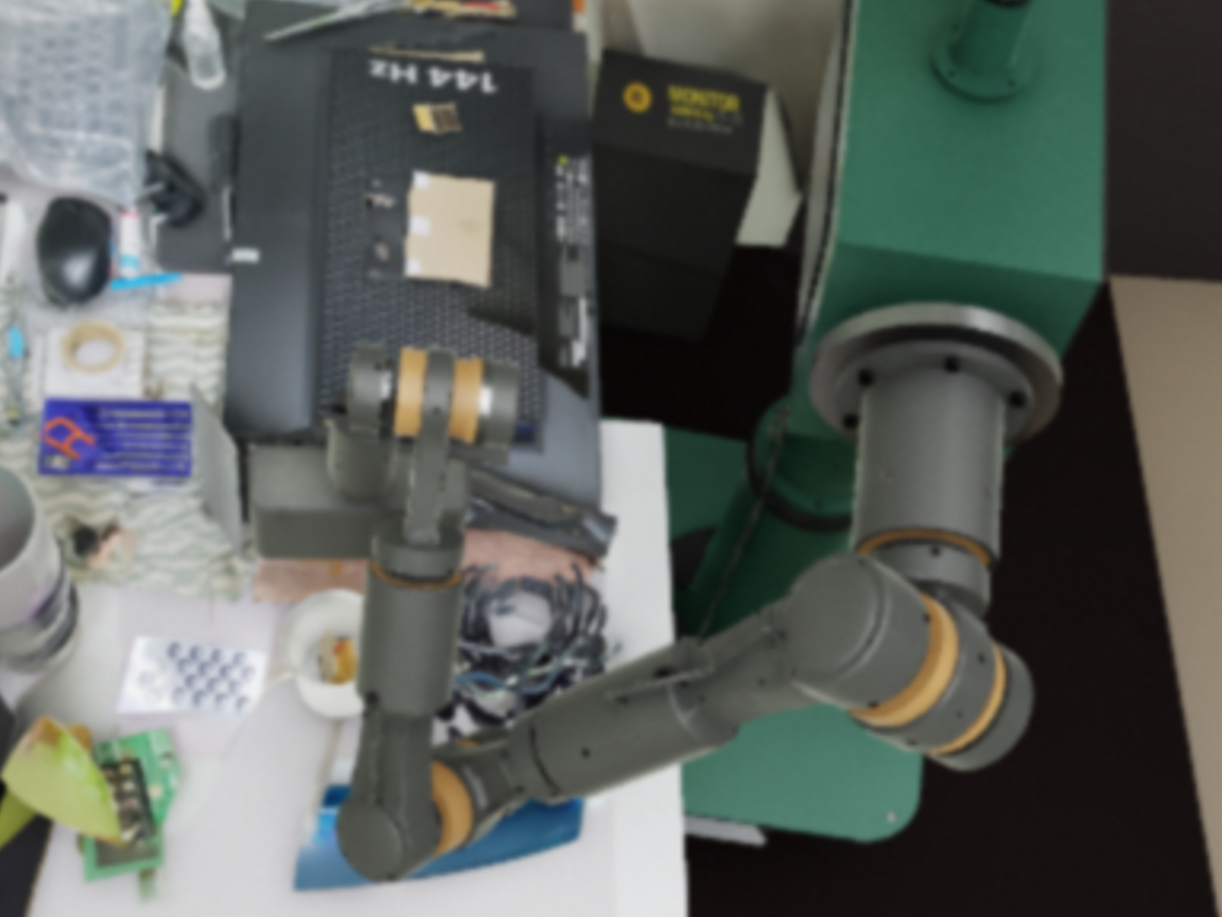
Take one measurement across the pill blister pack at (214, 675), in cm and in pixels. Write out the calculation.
Actual size ≈ 10.5 cm
Edges: (127, 675), (263, 675)
Apparent size = 263 - 127 = 136 px
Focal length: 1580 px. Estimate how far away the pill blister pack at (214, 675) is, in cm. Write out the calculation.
Distance from the camera = focal length × actual size / apparent size = 1580 × 10.5 / 136 = 122.0 cm
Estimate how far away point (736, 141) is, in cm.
201.5
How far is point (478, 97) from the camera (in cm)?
149.0
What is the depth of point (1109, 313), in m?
2.550
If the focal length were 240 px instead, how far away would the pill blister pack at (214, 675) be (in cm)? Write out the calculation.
Distance from the camera = focal length × actual size / apparent size = 240 × 10.5 / 136 = 18.5 cm
